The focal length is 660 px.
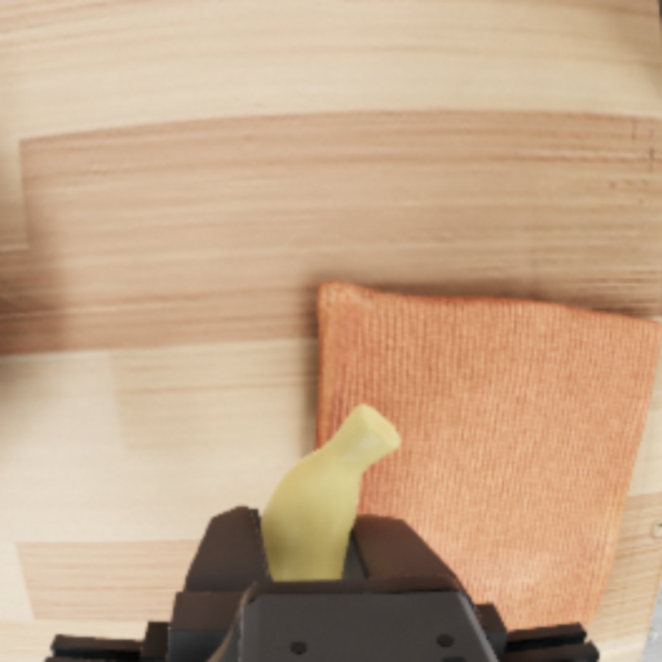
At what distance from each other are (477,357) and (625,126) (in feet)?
0.273

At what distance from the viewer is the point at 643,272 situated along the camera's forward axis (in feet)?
0.621

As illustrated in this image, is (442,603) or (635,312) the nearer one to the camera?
(442,603)

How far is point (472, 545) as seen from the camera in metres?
0.195

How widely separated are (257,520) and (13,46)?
14.0cm

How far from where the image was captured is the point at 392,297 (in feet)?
0.576

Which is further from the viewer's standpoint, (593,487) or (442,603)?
(593,487)

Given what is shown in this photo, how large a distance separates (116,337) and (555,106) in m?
0.140

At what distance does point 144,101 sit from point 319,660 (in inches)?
5.78

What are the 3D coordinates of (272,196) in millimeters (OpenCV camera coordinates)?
(-15, -36, 173)

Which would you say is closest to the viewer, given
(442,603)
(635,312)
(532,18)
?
(442,603)

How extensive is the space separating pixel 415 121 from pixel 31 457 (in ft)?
0.478

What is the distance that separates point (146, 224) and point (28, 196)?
0.034m

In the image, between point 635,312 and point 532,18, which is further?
point 635,312

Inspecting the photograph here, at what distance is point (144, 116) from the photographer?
0.540 ft

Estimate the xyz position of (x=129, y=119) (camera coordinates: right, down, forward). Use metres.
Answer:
(-0.052, -0.057, 0.164)

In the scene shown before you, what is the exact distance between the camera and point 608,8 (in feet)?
0.565

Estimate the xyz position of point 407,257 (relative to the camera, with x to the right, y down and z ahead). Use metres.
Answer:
(0.021, -0.020, 0.180)

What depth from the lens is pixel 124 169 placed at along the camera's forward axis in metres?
0.167

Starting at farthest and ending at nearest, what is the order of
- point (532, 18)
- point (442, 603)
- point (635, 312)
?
1. point (635, 312)
2. point (532, 18)
3. point (442, 603)

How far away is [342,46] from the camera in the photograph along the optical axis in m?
0.167

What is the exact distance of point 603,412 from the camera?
19.1 cm

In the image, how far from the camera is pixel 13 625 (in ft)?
0.624
